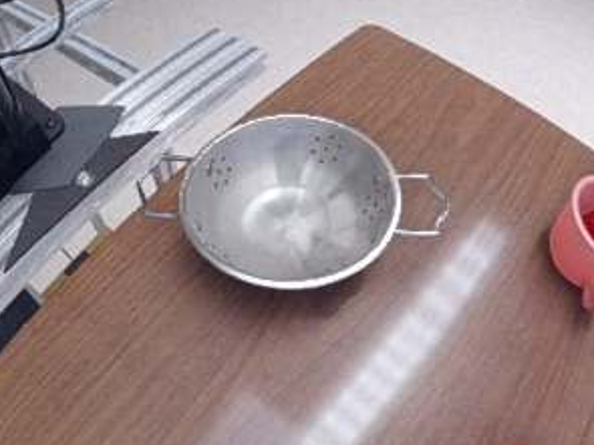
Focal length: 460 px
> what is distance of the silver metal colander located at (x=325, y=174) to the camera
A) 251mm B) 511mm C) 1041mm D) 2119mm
A)
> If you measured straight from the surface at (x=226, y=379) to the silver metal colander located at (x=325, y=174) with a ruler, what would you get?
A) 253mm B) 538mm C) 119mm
C)
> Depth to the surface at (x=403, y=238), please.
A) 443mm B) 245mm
B)
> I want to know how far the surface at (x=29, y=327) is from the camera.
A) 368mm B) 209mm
B)
